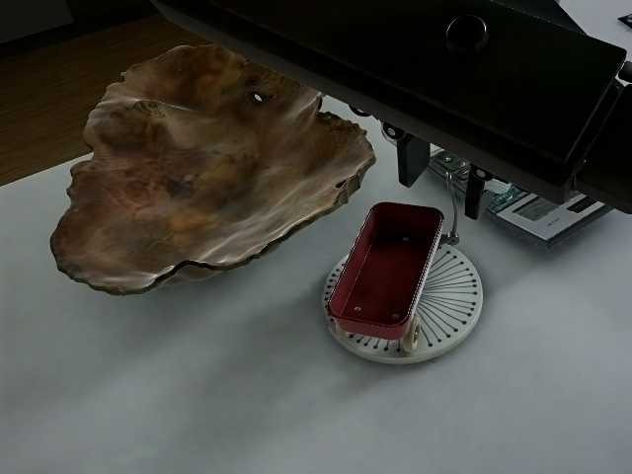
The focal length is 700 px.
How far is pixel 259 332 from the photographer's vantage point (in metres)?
0.467

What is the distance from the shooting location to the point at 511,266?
0.470 metres

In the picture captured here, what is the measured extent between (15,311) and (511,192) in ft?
1.218

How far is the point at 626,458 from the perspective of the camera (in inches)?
14.35

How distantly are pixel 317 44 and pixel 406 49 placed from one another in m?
0.024

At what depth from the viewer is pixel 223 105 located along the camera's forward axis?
631 mm

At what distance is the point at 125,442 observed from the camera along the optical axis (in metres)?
0.423

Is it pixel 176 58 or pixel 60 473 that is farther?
pixel 176 58

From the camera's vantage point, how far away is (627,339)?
415 mm

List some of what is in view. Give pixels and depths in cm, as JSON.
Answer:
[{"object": "brown wooden bowl", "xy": [161, 212], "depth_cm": 54.4}]

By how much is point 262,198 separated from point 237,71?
0.518 ft

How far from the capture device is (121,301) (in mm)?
509

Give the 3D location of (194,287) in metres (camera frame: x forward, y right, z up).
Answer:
(0.506, -0.088, -0.037)

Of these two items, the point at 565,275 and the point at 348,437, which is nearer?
the point at 348,437

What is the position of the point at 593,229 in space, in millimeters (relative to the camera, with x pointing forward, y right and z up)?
(480, 189, 5)

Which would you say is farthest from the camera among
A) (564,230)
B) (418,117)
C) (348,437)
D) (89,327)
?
(89,327)

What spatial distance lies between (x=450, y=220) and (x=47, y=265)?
312 mm

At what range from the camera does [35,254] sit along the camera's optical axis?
1.849 feet
